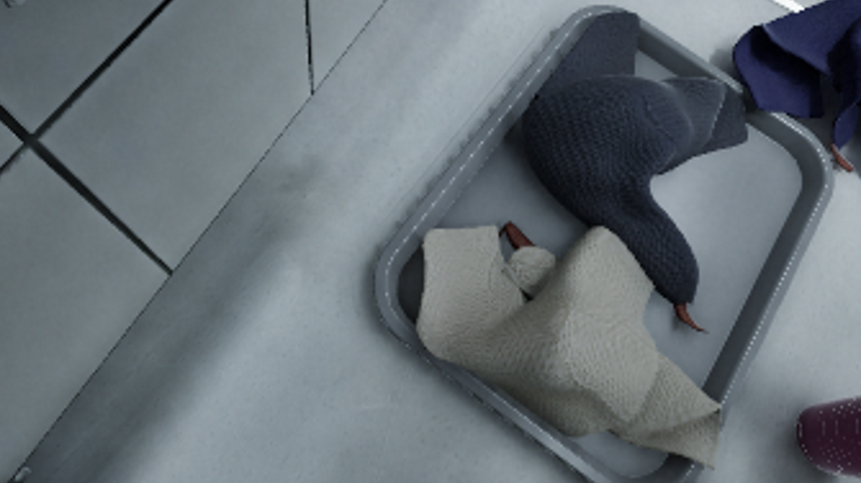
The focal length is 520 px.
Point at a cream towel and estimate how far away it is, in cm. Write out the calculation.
Position in the image: (469, 286)
Opposite edges: (552, 426), (598, 226)
Span in pixels = √((598 - 552)² + (426 - 226)²) = 205 px
Physical span ≈ 17.0 cm
Distance from the camera = focal length × physical span / span in pixels = 520 × 17.0 / 205 = 43.1 cm
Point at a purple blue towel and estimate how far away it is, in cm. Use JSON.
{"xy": [772, 55], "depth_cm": 55.0}
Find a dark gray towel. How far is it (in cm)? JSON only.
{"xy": [628, 134], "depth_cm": 42.6}
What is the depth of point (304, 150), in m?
0.459
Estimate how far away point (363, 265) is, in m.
0.436
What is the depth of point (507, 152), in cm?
48.1
